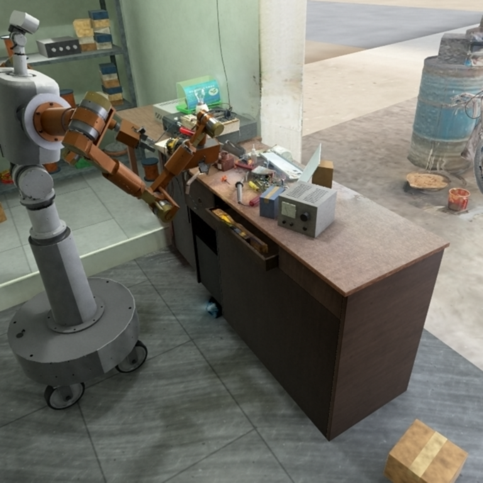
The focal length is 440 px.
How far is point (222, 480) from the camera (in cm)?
165.6
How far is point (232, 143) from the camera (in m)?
2.207
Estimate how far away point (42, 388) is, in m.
2.041
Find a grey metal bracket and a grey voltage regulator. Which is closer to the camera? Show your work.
Grey metal bracket: at (227, 146), depth: about 216.1 cm
Grey voltage regulator: at (308, 204), depth: about 151.9 cm
Comparison: 151.9 < 216.1
Closer to the camera: grey voltage regulator
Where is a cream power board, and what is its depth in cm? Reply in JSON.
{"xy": [190, 121], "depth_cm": 224.3}
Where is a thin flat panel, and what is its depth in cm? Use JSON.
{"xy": [312, 165], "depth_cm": 170.9}
